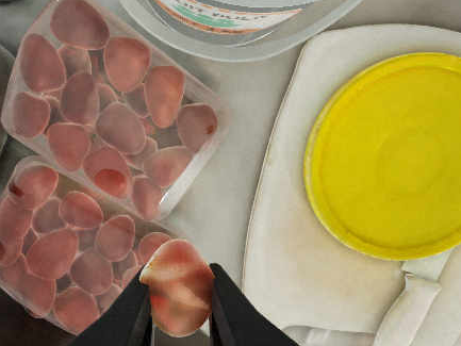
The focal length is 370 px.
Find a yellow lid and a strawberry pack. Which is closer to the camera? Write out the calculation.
Yellow lid: at (423, 178), depth ~ 29.8 cm
Strawberry pack: at (136, 105), depth ~ 24.6 cm
Comparison: 24.6 < 29.8
Closer: strawberry pack
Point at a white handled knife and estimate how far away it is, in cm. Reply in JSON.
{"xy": [408, 302], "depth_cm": 32.1}
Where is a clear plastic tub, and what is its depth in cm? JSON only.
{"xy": [213, 40], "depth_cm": 26.4}
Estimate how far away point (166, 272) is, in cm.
9.4
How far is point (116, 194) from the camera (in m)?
0.26
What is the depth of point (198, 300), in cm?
9.9
